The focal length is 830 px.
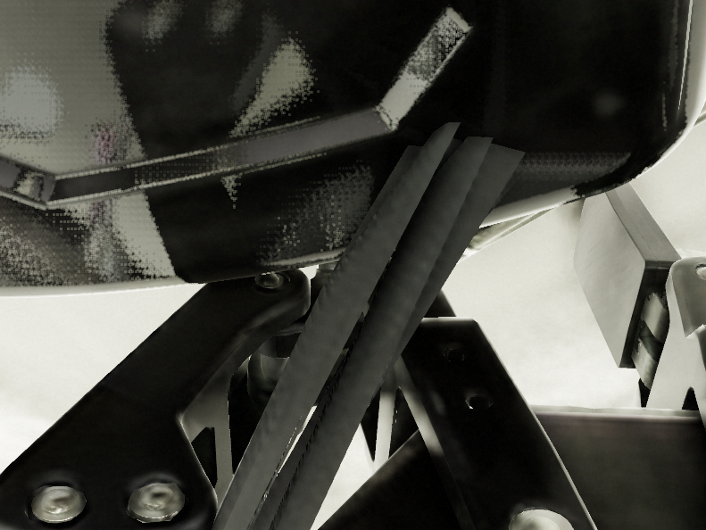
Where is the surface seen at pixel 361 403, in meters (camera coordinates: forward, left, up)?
(0.085, -0.001, -0.014)

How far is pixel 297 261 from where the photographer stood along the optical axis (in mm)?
109

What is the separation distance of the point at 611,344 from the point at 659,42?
7.9 centimetres

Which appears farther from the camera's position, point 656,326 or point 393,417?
point 656,326

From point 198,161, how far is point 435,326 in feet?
0.116

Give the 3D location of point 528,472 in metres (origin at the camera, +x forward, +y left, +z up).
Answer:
(0.083, -0.018, -0.021)

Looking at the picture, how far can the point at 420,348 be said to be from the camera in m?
0.101

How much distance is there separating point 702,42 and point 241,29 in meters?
0.046

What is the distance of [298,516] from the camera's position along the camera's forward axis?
83mm

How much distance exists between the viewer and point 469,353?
0.100 m

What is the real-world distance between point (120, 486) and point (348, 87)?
4.8 centimetres

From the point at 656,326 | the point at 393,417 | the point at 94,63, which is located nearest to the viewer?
the point at 94,63

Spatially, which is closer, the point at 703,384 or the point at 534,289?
the point at 703,384

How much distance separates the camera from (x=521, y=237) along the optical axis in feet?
0.592

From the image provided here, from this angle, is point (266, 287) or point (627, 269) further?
point (627, 269)

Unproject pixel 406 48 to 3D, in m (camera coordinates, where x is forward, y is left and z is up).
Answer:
(0.085, -0.005, 0.022)

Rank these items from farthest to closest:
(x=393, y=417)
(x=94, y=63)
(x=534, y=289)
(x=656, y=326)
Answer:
(x=534, y=289), (x=656, y=326), (x=393, y=417), (x=94, y=63)

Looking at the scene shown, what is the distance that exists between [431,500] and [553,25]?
5.0 centimetres

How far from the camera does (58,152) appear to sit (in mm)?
96

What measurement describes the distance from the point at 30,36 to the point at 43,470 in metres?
0.045

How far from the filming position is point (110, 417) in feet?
0.307

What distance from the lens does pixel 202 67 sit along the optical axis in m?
0.086

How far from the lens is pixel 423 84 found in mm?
86
